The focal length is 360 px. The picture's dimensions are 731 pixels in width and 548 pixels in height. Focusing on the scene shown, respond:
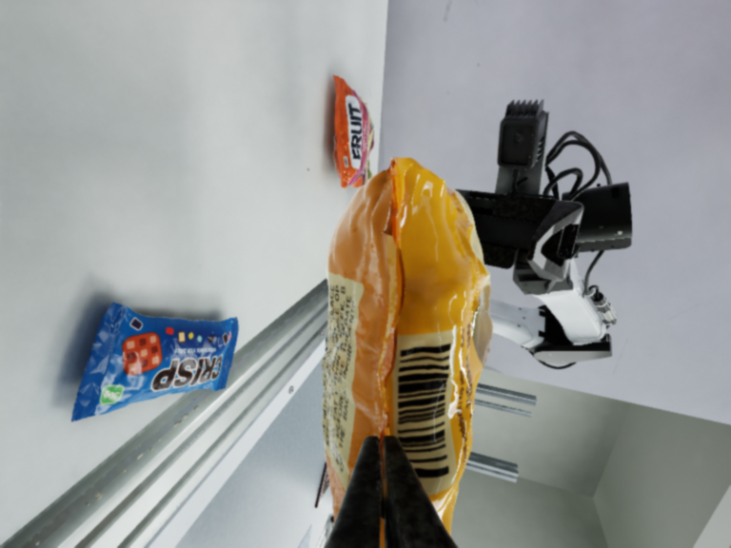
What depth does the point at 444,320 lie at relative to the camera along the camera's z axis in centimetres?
9.1

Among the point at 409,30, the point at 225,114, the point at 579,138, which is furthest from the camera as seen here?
the point at 409,30

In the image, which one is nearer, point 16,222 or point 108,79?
point 16,222

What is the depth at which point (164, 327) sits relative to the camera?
23.7 cm

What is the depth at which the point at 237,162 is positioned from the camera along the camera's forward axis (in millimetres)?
307

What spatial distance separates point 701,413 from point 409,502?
1062 mm

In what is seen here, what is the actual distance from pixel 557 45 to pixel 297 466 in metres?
0.824

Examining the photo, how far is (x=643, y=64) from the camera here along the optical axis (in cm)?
60.8

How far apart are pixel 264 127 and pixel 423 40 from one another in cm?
52.6

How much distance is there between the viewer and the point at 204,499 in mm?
307

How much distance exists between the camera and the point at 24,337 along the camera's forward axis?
0.174m

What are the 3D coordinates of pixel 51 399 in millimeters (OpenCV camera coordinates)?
(-168, 67, 191)

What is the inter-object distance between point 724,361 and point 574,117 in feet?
1.939

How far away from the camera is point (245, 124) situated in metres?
0.310

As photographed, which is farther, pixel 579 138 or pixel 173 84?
pixel 579 138

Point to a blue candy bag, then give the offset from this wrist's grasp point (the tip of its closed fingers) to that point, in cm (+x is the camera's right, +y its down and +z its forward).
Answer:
[142, 342], offset (-14.3, -0.4, 13.0)

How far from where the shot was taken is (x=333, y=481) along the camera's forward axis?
5.19 inches

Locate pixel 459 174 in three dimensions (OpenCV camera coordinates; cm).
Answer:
(20.2, -21.4, 76.5)
